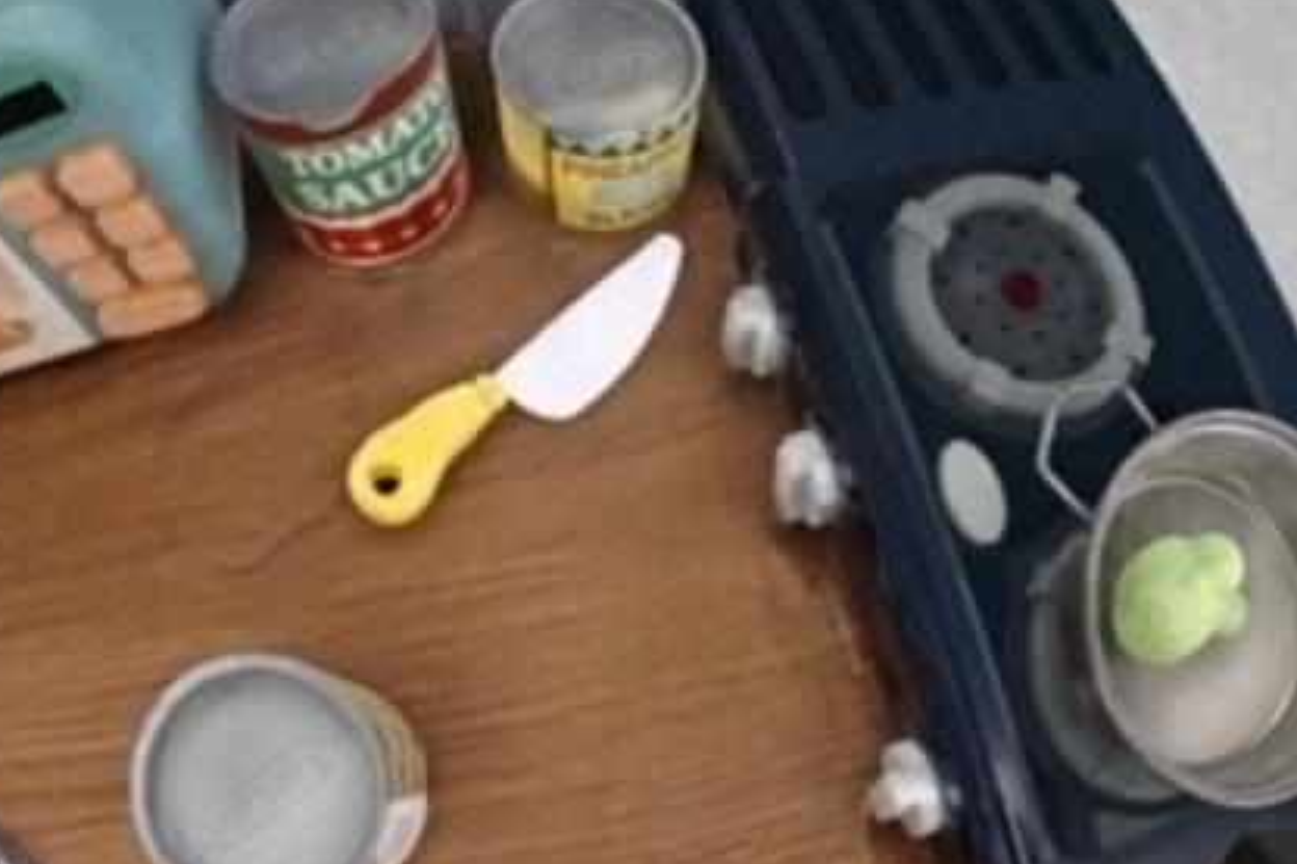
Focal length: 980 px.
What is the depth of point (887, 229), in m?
0.276
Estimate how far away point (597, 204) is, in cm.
30.4
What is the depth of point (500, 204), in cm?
32.5
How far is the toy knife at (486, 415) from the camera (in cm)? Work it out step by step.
True size ~ 12.1 cm
Endpoints: (358, 505), (673, 285)
Apparent size = sqrt((673 - 358)**2 + (505 - 285)**2) = 384 px
Depth = focal length * true size / apparent size = 980 * 12.1 / 384 = 30.9 cm
